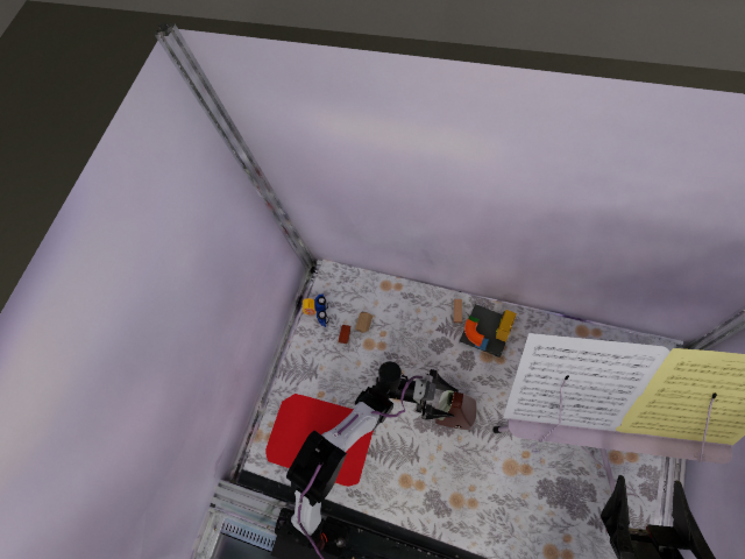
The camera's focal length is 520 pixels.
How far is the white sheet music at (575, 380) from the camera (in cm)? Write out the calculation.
True size: about 21.1 cm
Edge pixels: (515, 374), (644, 389)
Size in the image = sqrt((644 - 515)^2 + (389 - 374)^2) = 130 px
Distance = focal length * true size / size in the image = 520 * 21.1 / 130 = 84.4 cm
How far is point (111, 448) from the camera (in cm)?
103.1
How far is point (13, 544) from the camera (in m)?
0.850
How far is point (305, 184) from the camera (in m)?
1.307
